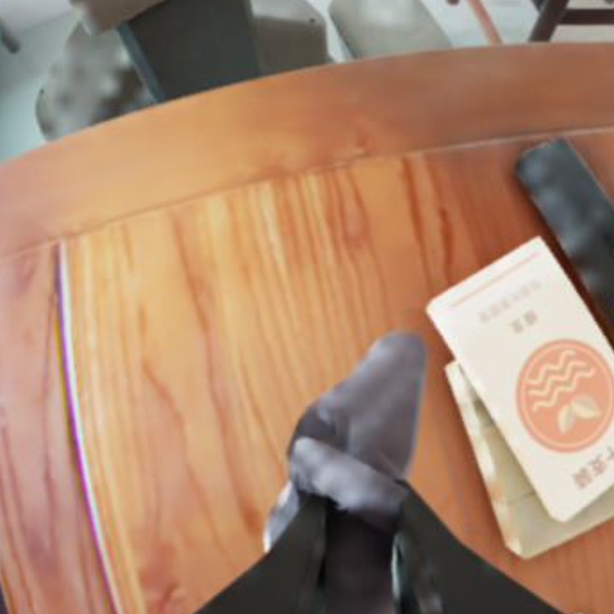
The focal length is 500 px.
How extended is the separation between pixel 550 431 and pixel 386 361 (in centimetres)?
8.2

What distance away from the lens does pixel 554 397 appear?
167mm

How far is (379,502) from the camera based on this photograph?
0.288 ft

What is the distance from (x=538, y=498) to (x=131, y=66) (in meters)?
0.676

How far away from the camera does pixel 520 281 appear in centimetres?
17.9

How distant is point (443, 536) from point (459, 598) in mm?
19

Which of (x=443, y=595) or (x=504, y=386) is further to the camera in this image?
(x=504, y=386)

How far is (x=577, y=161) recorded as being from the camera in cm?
21.3

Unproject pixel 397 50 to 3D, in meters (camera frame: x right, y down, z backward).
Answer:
(0.142, -0.424, -0.735)

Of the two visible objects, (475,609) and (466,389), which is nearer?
(475,609)

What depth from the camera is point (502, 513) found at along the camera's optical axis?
180 mm

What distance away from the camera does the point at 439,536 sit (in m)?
0.072

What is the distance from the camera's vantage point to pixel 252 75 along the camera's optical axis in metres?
0.494

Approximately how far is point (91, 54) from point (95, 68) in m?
0.031

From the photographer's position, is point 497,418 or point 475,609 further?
point 497,418

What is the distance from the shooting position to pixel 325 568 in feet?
0.315

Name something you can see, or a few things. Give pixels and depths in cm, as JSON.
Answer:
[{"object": "black remote control", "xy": [564, 195], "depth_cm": 20.9}, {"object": "beige cigarette packet", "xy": [514, 502], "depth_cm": 17.1}]

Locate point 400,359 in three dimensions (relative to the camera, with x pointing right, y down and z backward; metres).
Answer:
(0.025, 0.014, -0.132)
